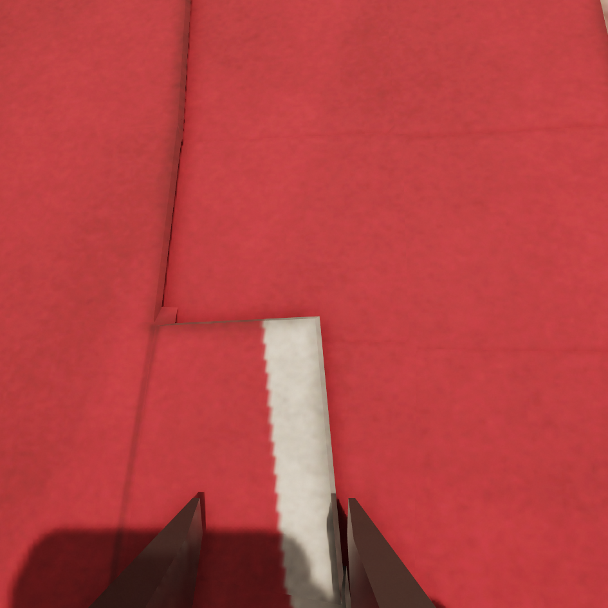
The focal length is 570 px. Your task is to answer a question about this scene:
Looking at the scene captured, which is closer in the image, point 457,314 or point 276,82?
point 457,314

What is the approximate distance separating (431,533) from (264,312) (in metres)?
0.076

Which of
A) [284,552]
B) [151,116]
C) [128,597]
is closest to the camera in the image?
[128,597]

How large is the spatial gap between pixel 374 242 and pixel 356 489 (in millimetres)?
72

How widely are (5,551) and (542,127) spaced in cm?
19.9

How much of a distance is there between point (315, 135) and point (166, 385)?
9.3 centimetres

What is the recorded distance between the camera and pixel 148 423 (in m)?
0.161

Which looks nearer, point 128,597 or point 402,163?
point 128,597

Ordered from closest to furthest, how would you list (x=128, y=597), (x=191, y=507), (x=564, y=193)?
(x=128, y=597) < (x=191, y=507) < (x=564, y=193)

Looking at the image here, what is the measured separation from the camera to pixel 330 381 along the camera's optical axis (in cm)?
16.3

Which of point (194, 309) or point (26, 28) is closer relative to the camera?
point (194, 309)

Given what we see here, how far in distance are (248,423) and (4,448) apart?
0.070 m

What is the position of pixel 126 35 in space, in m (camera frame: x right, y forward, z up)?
(-0.063, 0.205, 0.096)

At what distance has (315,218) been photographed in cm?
17.9

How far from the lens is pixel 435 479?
152mm

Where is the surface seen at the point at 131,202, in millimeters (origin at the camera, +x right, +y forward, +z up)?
(-55, 183, 32)

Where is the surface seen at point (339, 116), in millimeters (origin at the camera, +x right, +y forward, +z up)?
(12, 190, 62)

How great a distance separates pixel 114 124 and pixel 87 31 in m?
0.043

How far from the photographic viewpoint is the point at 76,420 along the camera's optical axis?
0.537ft

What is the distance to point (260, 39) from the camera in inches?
8.00

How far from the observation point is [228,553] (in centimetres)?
14.8

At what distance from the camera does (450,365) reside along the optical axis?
16.0cm

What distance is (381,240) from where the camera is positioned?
174mm
